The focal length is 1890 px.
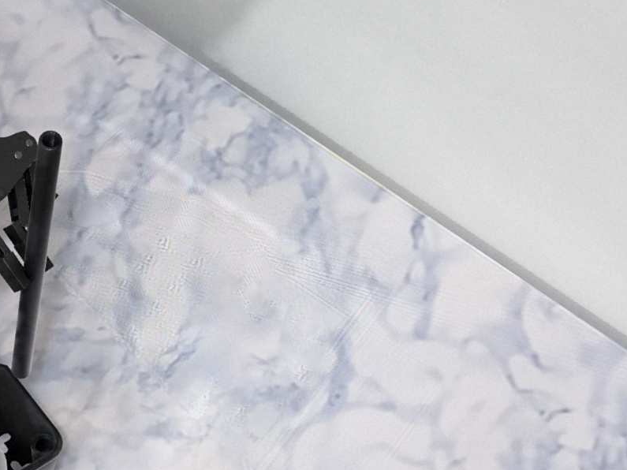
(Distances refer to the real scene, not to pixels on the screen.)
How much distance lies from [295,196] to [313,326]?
0.116 metres

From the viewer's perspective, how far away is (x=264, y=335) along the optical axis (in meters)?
1.391

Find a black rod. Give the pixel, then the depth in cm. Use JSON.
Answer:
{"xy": [42, 219], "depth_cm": 100.7}

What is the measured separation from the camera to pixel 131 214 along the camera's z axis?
1.433 m

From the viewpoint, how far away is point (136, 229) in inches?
56.14

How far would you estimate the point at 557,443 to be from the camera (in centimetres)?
137.6

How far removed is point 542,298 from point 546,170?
12.1 cm

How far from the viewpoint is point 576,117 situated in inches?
51.54

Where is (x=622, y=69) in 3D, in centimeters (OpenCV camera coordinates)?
(20.3, -10.9, 124.9)

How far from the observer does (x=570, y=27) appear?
4.109 feet

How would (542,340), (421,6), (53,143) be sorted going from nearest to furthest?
(53,143)
(421,6)
(542,340)

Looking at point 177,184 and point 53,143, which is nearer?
point 53,143

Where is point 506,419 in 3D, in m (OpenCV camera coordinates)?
(0.141, 0.134, 1.381)

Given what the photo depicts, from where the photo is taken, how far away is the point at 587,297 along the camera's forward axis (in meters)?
1.440

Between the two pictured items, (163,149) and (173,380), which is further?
(163,149)

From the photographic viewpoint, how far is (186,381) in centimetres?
136.2

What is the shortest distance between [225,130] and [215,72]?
0.240ft

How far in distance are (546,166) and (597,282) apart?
0.110 metres
